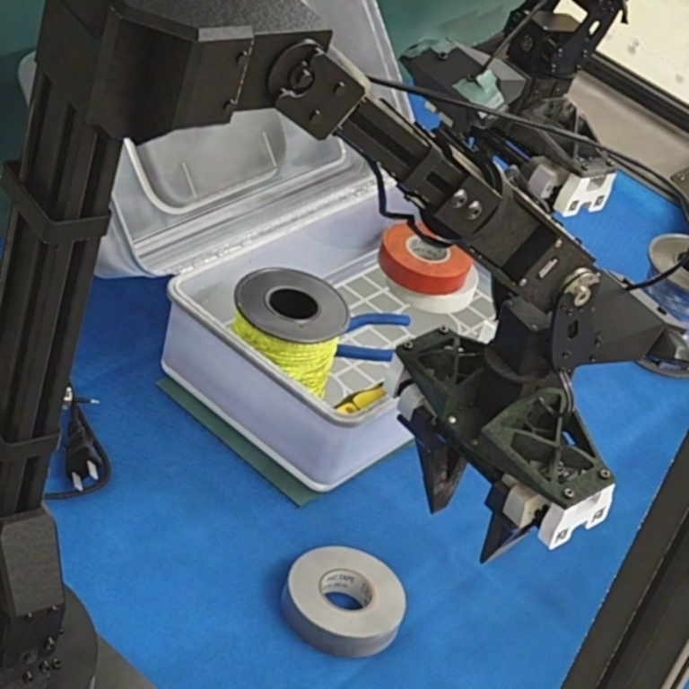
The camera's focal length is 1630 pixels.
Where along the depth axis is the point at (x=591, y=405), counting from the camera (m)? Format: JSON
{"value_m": 1.243}
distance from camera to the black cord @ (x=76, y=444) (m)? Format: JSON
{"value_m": 1.048}
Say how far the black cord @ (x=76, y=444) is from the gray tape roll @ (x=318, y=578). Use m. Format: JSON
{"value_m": 0.181}
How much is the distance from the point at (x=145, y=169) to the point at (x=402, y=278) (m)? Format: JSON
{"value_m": 0.215}
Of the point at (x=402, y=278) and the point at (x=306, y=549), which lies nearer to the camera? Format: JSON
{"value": "point at (x=306, y=549)"}
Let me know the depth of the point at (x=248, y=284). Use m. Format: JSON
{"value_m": 1.106}
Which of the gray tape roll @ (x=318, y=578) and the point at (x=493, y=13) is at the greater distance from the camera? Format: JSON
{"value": "point at (x=493, y=13)"}
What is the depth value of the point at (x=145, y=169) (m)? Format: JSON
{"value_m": 1.200}
